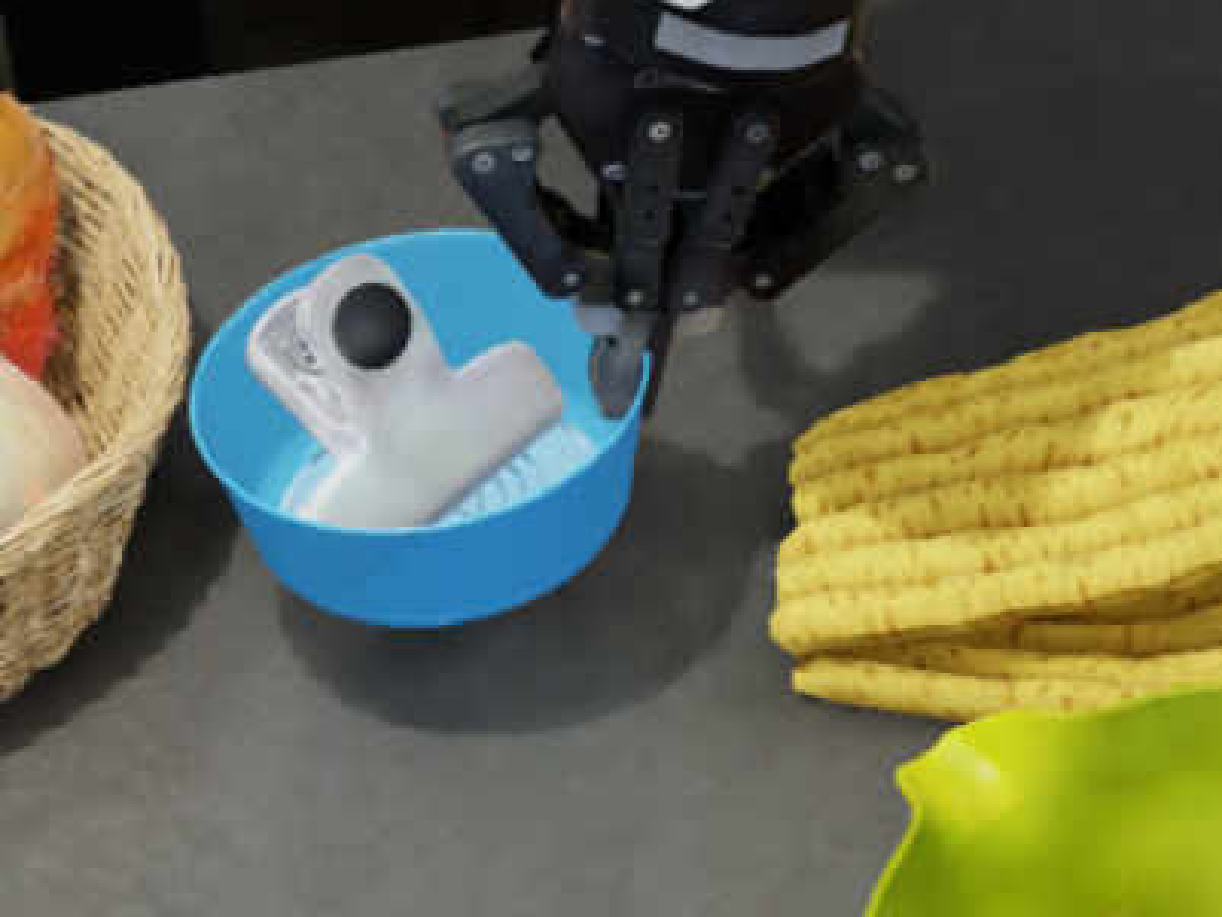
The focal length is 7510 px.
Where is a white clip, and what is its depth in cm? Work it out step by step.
Location: (422, 455)
Endpoints: (295, 289), (468, 497)
Size in pixels = sqrt((468 - 295)^2 + (497 - 289)^2) = 271 px
Physical size ≈ 7.1 cm
Distance = focal length * physical size / size in pixels = 7510 * 7.1 / 271 = 196.8 cm
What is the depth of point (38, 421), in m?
1.952
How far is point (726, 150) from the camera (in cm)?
188.0
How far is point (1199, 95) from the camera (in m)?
2.126
